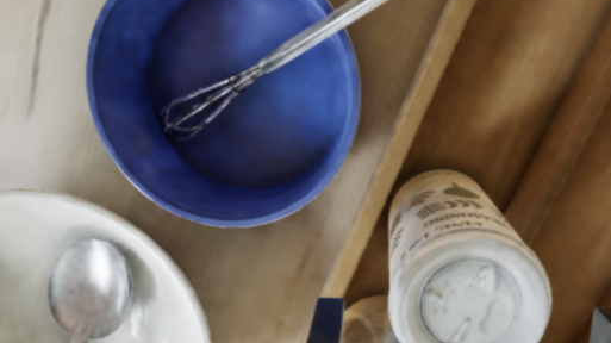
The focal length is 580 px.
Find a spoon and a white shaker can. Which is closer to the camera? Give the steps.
Spoon: pixel (80, 285), depth: about 28.6 cm
White shaker can: pixel (465, 253), depth: about 17.1 cm
Comparison: 17.1 < 28.6
Closer: white shaker can
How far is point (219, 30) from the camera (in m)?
0.260
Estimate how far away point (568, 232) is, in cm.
28.1
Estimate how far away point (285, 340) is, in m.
0.310
